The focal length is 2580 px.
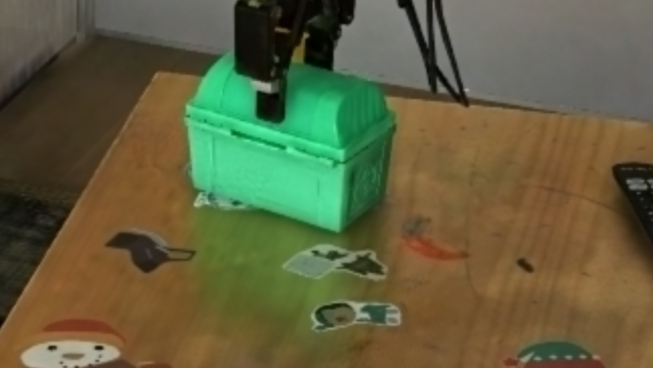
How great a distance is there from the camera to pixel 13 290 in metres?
3.65

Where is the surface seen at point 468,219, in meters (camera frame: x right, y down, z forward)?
(0.105, 0.026, 1.917)

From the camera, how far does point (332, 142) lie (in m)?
1.86

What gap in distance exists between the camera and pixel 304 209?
1902mm

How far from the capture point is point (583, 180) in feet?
6.49

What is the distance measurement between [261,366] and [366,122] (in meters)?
0.24

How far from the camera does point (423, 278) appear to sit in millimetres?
1838

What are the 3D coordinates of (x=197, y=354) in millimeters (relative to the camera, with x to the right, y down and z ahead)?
(-87, 115, 1737)

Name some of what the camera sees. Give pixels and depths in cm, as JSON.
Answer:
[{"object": "black remote control", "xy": [635, 187], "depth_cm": 193.3}]

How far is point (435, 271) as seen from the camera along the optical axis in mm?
1846

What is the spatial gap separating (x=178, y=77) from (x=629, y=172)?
39.6cm

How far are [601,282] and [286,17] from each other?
0.29 metres

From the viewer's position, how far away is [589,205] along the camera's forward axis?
1.94 m

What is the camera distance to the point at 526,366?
1734 mm

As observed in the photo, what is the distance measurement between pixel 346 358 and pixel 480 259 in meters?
0.17
